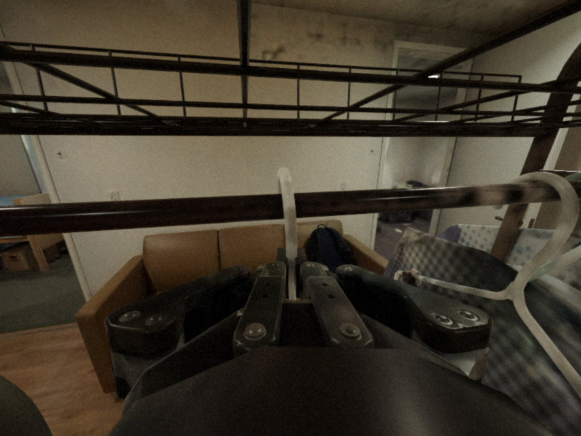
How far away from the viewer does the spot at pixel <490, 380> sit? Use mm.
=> 267
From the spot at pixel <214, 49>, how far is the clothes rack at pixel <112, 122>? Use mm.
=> 1841
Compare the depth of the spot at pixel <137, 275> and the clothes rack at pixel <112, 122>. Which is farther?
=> spot at pixel <137, 275>
